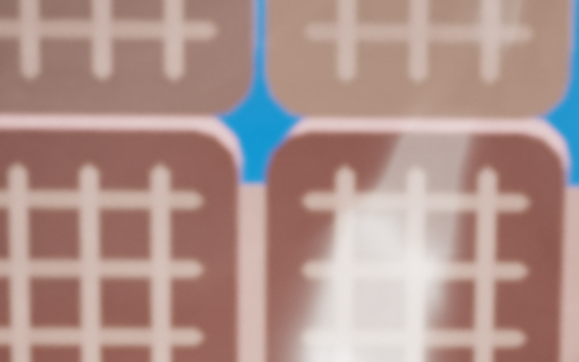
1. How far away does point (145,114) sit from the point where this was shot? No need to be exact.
2 inches.
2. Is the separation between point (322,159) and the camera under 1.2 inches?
No.
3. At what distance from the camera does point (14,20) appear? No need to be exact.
2 inches.
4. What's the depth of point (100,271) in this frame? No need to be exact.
2 inches.
